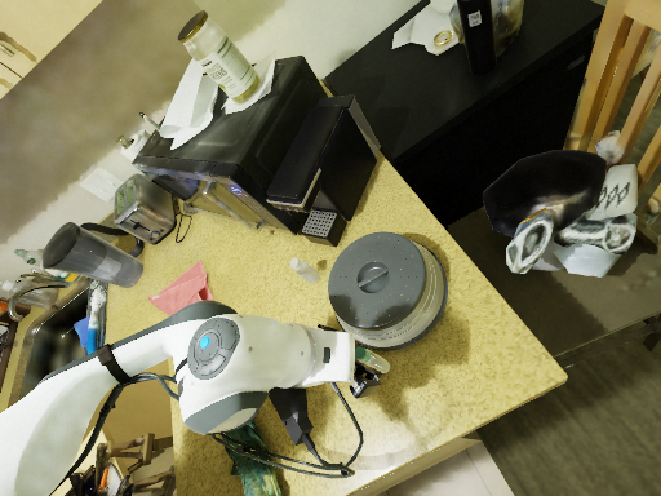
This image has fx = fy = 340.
Say whether the point at (652, 346) is located less than 300 centimetres from the camera that shot this. True or false? True.
Who is nearer to the camera, the drip tray located at (320, 226) or the point at (105, 291)? drip tray located at (320, 226)
For this image, is the pitcher located at (88, 260) less than 74 centimetres away from the camera? True or false? False.
Give me the range from the camera to the grey microwave plate cover located at (366, 273). Report lengths in cm. Leave out the unit. 73.5
How far is the white curled paper sheet located at (195, 116) from where the picture was taken? Report lengths in cm. Leave out the unit. 95.2
How far into the scene is the black coffee machine located at (341, 145), counting from the camera? Report lengths in cm. Leave out the unit. 81.4
Estimate the real-world distance between the point at (116, 29) and the white curled paper sheet located at (195, 116). Report lengths in cm. Leave out the unit. 39.8
